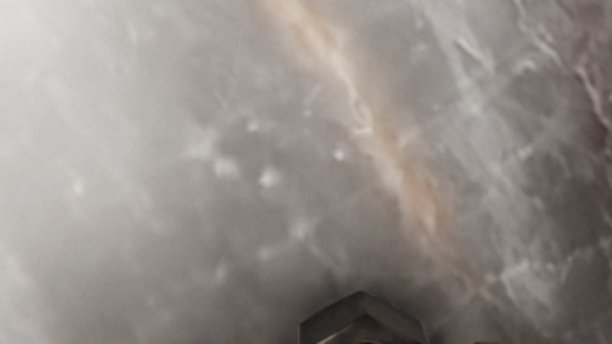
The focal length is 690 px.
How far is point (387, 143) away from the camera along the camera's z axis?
0.110 meters

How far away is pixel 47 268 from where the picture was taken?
0.378ft

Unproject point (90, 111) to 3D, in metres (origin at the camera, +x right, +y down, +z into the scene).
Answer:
(-0.034, -0.009, 0.109)

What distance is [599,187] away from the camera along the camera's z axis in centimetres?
11.1

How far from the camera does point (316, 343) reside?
0.104m

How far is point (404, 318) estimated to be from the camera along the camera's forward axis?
4.38 inches

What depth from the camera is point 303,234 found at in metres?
0.113

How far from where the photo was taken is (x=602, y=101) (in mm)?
108

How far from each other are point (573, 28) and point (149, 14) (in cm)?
6.6

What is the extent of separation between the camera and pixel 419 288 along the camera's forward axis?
11.5 centimetres

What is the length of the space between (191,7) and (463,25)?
0.042 metres

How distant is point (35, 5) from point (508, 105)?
75 millimetres

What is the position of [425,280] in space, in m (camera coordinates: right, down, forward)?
(0.020, 0.018, 0.115)

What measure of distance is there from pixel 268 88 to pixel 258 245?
0.085 ft

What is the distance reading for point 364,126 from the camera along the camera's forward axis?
10.9 cm

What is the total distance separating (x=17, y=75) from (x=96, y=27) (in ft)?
0.048

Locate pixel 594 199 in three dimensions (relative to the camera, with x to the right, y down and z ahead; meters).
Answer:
(0.048, 0.005, 0.112)
